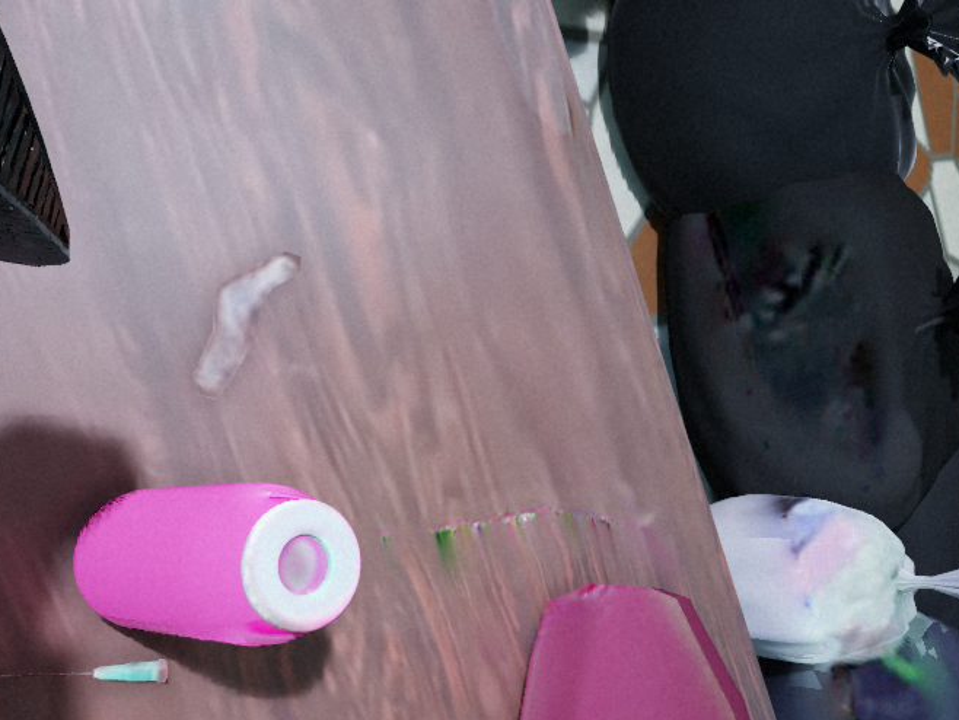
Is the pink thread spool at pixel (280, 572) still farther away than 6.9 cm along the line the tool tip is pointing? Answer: No
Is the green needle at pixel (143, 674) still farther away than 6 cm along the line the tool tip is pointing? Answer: Yes
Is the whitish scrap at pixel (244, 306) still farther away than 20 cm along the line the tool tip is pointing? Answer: No
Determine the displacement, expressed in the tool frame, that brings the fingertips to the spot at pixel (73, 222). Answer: Left: 5.8 cm, up: 9.1 cm and forward: 10.0 cm
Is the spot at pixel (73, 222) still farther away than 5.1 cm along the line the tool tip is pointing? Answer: Yes
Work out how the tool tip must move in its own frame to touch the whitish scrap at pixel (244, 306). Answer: Left: 1.7 cm, up: 7.2 cm and forward: 13.6 cm
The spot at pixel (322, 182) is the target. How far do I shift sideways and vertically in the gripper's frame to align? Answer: Right: 0.3 cm and up: 12.3 cm
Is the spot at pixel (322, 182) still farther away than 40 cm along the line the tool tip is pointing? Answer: No
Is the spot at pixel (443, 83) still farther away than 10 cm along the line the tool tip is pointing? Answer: Yes
